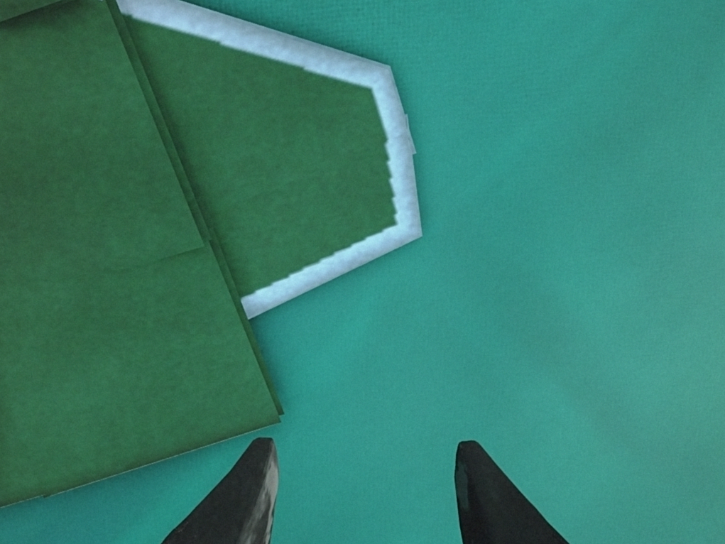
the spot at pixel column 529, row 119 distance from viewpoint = 21 cm
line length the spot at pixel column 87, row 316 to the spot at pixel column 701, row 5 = 22 cm
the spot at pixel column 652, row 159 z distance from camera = 22 cm
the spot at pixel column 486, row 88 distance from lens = 21 cm
